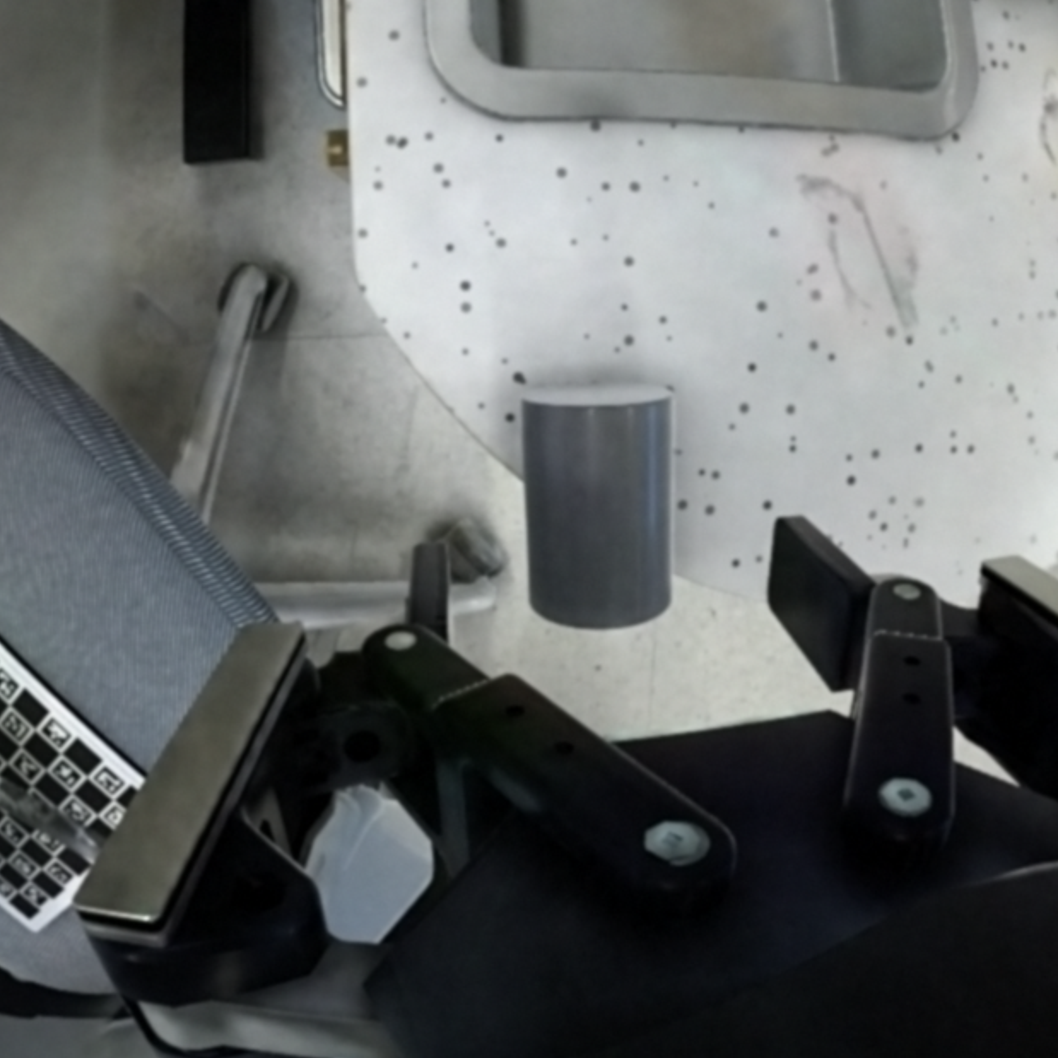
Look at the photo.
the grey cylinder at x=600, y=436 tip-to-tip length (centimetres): 7
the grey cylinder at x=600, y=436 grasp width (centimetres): 4
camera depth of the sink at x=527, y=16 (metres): 0.27
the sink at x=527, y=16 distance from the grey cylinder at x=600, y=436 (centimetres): 18
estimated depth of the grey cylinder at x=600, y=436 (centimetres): 20
